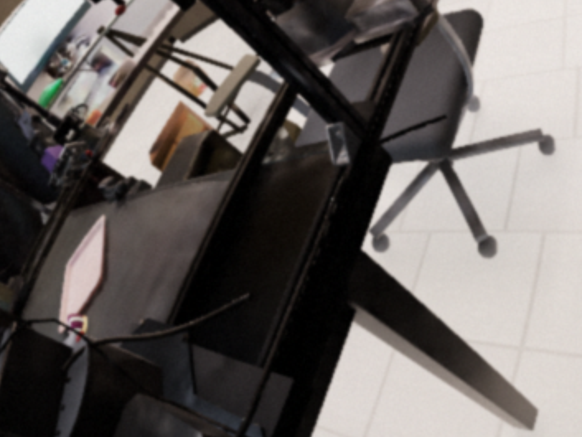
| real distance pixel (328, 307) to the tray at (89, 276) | 56.3 centimeters |
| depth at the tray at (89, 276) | 77.4 centimeters |
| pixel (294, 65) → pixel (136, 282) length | 40.0 centimeters |
